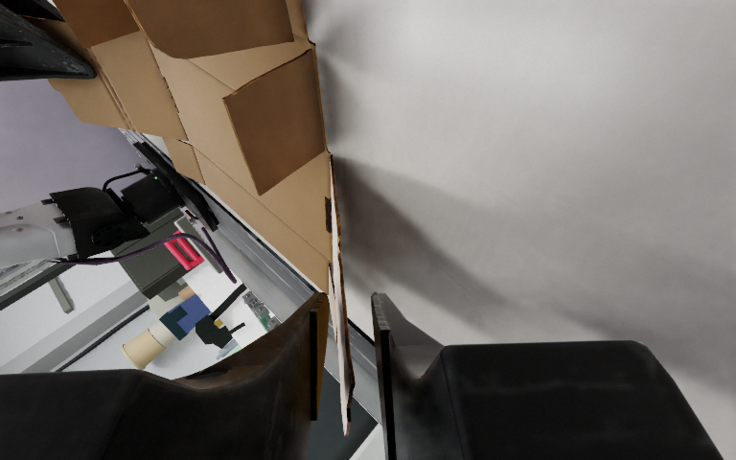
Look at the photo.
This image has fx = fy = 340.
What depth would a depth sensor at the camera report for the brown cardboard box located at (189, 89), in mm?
About 235 millimetres

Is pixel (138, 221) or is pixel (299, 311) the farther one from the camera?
Pixel (138, 221)

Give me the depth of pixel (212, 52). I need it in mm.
About 95 millimetres

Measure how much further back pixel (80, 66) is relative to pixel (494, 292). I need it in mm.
About 118 millimetres

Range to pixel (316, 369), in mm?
About 118 millimetres

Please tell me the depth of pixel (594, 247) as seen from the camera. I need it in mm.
About 93 millimetres

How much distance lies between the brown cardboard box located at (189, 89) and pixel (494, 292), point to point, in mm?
About 232 millimetres

